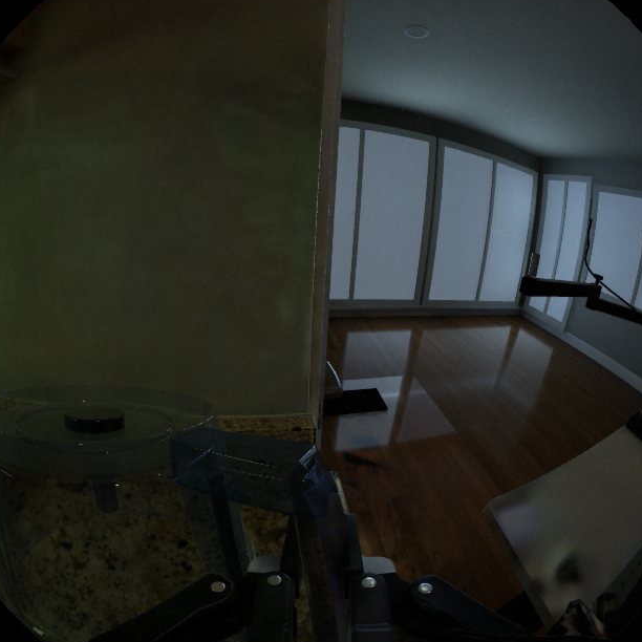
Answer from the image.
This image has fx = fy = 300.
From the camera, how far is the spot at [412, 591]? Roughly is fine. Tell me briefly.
Close to 6cm.
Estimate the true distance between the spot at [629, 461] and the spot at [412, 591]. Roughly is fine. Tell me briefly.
Looks like 65cm.
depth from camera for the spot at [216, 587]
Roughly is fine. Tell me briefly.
About 6cm.
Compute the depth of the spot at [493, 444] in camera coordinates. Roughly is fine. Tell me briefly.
Estimated at 149cm.
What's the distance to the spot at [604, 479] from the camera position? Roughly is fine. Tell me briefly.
29cm or so.
